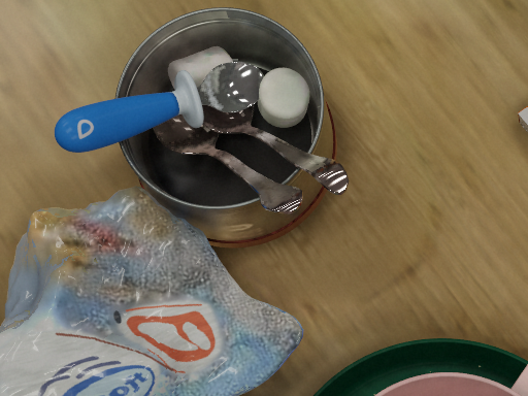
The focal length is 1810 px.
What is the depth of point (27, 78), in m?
1.075
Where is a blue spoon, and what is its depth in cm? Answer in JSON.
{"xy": [222, 80], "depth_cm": 100.1}
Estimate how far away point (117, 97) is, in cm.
97.4
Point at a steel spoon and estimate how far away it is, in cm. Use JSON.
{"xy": [332, 172], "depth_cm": 92.3}
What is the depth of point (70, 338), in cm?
94.7
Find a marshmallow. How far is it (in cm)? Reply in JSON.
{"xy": [284, 93], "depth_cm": 99.6}
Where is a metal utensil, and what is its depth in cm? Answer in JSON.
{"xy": [192, 141], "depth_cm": 101.8}
